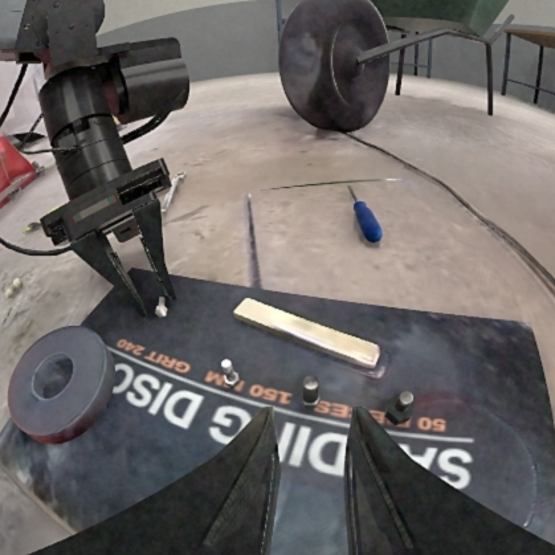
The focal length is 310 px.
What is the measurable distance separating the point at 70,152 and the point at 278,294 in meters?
0.19

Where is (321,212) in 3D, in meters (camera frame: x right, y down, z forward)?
(0.051, -0.076, 0.348)

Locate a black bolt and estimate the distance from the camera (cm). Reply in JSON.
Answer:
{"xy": [395, 415], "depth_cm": 14.5}

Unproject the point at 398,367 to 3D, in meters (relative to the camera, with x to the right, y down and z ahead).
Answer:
(0.077, 0.059, 0.180)

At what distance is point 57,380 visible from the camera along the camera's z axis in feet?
0.60

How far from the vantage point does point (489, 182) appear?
407 millimetres

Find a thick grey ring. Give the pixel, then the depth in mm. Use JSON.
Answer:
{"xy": [33, 366], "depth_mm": 176}

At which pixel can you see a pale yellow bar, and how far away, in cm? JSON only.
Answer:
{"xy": [368, 353], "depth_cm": 18.5}

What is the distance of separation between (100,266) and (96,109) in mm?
118

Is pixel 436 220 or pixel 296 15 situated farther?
pixel 296 15

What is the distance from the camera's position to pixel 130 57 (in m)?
0.18

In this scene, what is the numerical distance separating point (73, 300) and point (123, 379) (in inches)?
5.23

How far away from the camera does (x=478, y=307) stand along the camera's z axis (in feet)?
0.70

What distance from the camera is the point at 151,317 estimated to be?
23.1 centimetres

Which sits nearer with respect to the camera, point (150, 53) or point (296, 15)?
point (150, 53)

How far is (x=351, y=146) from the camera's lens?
546 mm

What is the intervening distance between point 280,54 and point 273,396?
573 mm

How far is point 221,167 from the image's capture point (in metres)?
0.49

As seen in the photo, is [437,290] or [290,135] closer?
[437,290]

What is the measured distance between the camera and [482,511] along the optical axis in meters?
0.03
